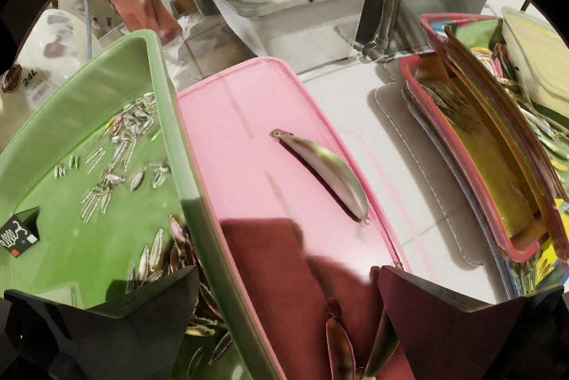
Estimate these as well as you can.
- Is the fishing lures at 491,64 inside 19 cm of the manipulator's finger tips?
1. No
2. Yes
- 1
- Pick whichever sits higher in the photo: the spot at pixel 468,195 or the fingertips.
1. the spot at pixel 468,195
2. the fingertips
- 1
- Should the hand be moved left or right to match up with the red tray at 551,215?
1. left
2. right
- 2
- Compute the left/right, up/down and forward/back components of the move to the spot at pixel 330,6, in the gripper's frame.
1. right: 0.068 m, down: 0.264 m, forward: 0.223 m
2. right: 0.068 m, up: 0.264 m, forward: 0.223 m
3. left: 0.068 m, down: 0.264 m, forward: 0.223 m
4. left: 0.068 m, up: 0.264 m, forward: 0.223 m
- 2
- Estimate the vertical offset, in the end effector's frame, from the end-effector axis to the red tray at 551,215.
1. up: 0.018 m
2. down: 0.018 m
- 1
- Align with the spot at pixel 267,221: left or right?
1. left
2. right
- 1
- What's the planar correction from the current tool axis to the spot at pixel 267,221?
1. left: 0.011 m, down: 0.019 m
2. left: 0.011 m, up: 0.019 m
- 2
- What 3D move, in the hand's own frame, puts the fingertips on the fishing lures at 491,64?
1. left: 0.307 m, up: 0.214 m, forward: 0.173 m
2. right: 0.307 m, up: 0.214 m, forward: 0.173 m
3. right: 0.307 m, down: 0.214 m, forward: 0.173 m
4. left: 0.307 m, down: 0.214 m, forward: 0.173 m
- 2
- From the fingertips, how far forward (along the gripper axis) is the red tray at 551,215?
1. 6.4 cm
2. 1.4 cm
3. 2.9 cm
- 1
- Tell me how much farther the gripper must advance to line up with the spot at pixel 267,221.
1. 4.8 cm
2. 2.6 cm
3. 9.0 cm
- 2
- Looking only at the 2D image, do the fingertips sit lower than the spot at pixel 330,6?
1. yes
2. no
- 1
